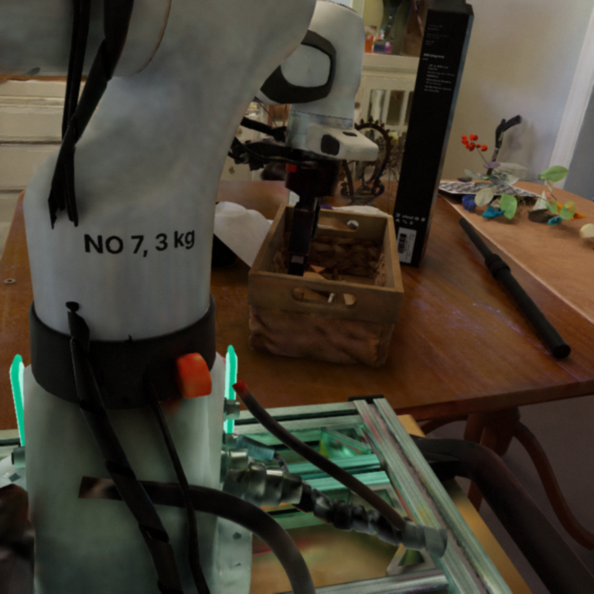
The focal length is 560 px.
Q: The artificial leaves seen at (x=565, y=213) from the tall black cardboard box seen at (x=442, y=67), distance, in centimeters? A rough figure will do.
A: 57
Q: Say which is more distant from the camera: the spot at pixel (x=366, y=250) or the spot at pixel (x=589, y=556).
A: spot at pixel (x=589, y=556)
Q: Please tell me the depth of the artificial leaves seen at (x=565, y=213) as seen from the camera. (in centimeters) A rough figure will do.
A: 131
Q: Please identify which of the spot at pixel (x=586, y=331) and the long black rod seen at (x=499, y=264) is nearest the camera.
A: spot at pixel (x=586, y=331)
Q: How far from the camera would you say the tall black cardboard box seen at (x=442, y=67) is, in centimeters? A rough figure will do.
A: 92
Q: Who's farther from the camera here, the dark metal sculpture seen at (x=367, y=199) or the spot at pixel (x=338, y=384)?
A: dark metal sculpture seen at (x=367, y=199)
